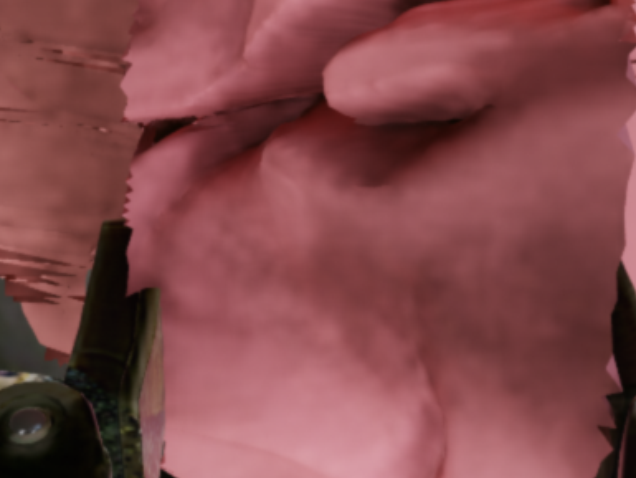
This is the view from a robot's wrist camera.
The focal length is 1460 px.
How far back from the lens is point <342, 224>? Looks like 147 mm.
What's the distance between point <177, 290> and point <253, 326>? It's about 10 mm.
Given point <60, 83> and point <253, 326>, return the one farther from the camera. Point <60, 83> is deeper.
